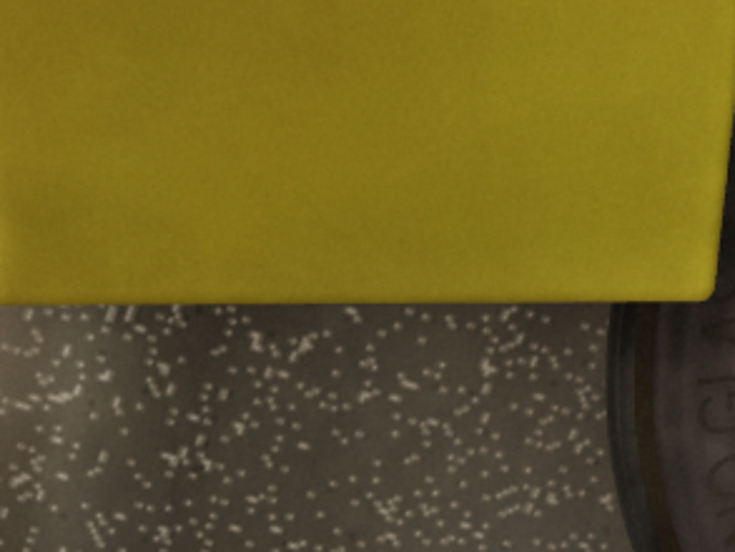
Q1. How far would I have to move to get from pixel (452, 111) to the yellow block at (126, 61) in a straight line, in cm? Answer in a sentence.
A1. The direct distance between pixel (452, 111) and the yellow block at (126, 61) works out to 2.6 cm.

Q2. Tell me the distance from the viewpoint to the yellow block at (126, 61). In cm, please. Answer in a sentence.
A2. The range from the camera to the yellow block at (126, 61) is 13.5 cm.

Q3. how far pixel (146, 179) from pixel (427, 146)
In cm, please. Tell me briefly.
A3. Straight-line distance, pixel (146, 179) to pixel (427, 146): 2.2 cm.

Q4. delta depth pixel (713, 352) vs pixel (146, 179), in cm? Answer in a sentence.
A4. The depth gap between pixel (146, 179) and the farther pixel (713, 352) is 4.3 cm.

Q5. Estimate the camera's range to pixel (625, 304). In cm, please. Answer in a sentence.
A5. Pixel (625, 304) is at a depth of 17.9 cm.

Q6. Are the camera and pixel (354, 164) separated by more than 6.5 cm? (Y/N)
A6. Y

